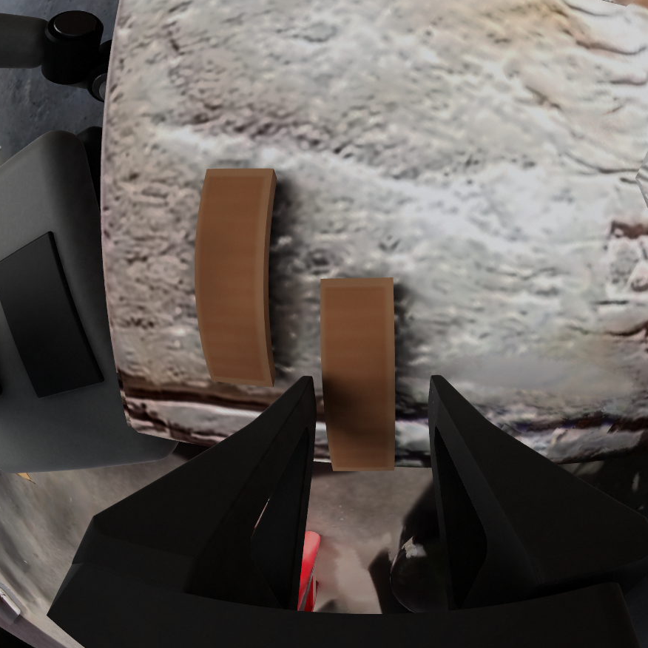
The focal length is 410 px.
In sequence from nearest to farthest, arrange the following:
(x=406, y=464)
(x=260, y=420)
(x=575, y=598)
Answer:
1. (x=575, y=598)
2. (x=260, y=420)
3. (x=406, y=464)

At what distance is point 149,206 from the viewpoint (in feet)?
0.41

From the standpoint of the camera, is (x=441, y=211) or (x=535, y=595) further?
(x=441, y=211)

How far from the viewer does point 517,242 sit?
11.4 cm

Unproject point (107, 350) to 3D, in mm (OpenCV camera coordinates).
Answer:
(-274, 39, 475)

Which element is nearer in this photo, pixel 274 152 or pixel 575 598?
pixel 575 598

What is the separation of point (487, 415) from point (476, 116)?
9.8cm

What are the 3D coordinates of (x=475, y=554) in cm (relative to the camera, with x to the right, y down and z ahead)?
(3.4, 5.6, 8.4)

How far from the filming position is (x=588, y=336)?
11.9 centimetres

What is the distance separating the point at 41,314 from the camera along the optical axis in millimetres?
461

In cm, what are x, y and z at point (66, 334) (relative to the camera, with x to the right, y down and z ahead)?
(-33.2, 2.3, 46.3)

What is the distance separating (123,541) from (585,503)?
0.204ft

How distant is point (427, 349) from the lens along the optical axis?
0.13 meters

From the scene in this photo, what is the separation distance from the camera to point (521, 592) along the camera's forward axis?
0.04m

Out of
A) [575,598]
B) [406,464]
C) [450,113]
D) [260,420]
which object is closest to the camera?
[575,598]

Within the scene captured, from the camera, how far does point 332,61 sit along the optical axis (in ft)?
0.35

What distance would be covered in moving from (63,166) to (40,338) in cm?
22.5

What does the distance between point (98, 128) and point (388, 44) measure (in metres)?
0.56

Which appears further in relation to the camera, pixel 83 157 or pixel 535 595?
pixel 83 157

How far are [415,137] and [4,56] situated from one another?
1.385 feet

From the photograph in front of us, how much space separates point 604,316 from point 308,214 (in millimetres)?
104

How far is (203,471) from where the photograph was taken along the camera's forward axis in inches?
2.53

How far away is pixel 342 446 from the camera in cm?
12.8
